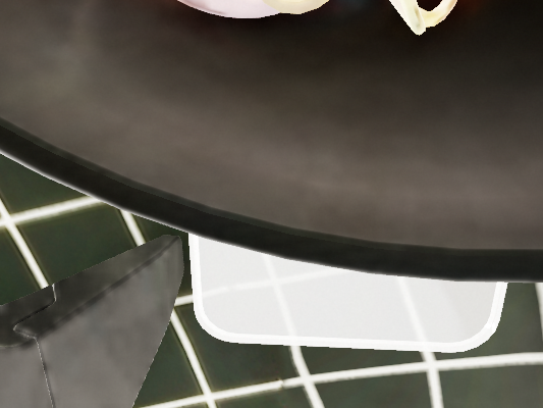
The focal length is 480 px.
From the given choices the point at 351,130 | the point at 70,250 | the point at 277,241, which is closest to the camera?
the point at 277,241

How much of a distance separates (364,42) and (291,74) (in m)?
0.01

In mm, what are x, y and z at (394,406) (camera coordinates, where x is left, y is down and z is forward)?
(-37, 61, 142)

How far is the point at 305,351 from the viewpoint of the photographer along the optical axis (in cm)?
14.0

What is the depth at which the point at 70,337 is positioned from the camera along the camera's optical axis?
0.07m

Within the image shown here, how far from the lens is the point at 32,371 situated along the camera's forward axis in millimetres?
64

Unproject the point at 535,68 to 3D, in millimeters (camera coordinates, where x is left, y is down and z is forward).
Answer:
(-38, -20, 68)

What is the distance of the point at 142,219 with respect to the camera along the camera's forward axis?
0.429ft

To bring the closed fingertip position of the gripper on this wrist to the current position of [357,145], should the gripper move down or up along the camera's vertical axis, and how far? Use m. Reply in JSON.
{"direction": "up", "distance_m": 0.022}

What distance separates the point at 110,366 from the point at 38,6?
58 millimetres

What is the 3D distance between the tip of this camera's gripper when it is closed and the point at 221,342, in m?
0.05

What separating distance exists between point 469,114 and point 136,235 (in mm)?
96

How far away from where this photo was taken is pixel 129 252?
10.0cm

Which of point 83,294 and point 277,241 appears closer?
point 277,241

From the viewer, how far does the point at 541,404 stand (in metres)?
0.13

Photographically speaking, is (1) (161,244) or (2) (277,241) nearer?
(2) (277,241)

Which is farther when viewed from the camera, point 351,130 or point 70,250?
point 70,250

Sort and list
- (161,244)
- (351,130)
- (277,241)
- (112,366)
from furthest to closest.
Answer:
(161,244)
(112,366)
(351,130)
(277,241)

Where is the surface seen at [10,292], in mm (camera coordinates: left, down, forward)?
(77, 26, 143)

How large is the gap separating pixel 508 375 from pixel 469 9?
0.10 m

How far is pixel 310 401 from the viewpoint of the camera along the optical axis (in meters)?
0.14

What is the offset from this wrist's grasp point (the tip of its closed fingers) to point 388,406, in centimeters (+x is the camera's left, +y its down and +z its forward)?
(-1.4, 4.6, 3.0)

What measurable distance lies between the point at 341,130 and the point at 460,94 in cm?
2.0

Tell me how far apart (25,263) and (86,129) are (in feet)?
0.35

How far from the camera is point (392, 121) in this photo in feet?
0.21

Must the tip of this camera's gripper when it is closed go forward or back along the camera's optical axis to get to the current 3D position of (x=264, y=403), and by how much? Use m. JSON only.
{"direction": "forward", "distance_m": 0.034}

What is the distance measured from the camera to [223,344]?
0.14 metres
